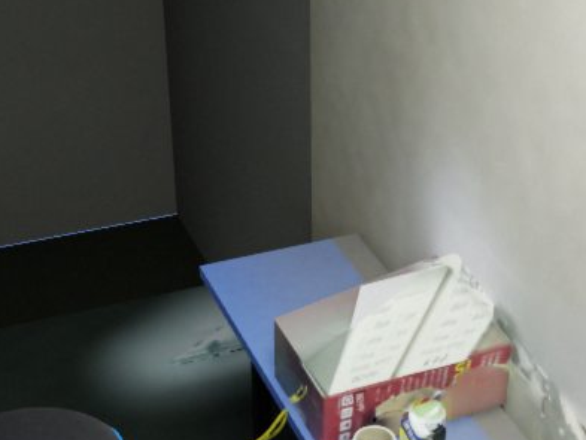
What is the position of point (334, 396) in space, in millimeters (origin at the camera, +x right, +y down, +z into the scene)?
(56, 239, 1669)

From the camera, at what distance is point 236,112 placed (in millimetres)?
2952

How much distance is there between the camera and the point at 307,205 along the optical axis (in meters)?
2.583

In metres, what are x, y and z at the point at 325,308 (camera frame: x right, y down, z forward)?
(0.049, 0.132, 1.845)

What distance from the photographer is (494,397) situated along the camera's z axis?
180.0cm

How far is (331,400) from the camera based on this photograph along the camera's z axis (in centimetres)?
167.1

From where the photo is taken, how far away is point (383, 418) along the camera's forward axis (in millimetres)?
1728

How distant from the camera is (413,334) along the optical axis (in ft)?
5.817

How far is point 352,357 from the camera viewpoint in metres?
1.728

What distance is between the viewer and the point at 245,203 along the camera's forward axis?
119.24 inches

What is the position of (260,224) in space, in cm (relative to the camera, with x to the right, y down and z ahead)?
(-7.7, 1.1, 294.2)

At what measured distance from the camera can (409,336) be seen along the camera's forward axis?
1770mm
